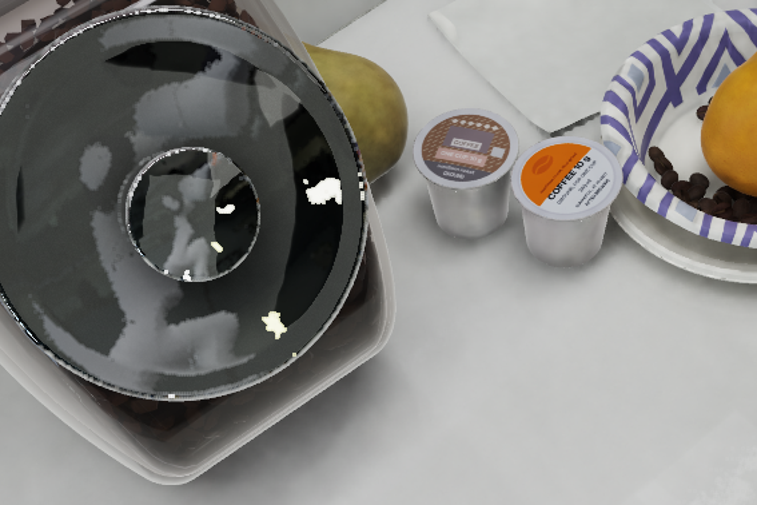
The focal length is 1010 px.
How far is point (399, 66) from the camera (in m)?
0.58
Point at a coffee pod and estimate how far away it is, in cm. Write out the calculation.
Position in the image: (465, 144)
Opposite edges: (465, 108), (465, 239)
Apparent size = 239 - 108 = 131 px
True size ~ 6.3 cm
Depth = focal length * true size / apparent size = 1010 * 6.3 / 131 = 48.6 cm
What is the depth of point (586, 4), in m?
0.58
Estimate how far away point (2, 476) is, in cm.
47.3
